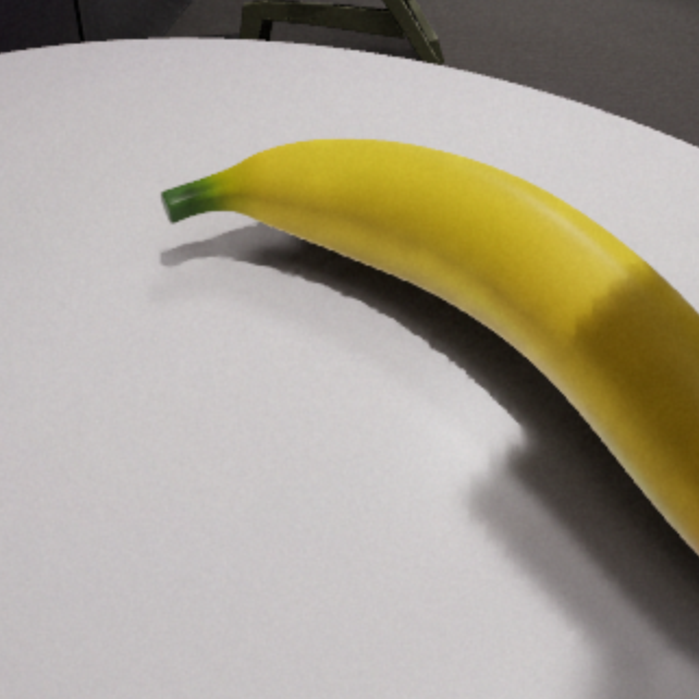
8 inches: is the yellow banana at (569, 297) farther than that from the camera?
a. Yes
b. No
b. No
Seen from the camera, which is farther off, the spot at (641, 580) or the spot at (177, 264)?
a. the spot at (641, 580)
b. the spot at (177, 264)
b. the spot at (177, 264)
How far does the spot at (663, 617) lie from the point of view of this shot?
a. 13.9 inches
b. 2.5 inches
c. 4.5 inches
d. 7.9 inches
c. 4.5 inches
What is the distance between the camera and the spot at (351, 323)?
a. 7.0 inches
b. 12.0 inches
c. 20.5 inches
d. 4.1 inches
a. 7.0 inches
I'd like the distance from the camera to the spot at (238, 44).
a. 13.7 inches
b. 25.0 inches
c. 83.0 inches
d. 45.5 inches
a. 13.7 inches
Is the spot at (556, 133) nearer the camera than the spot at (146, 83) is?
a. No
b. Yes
b. Yes
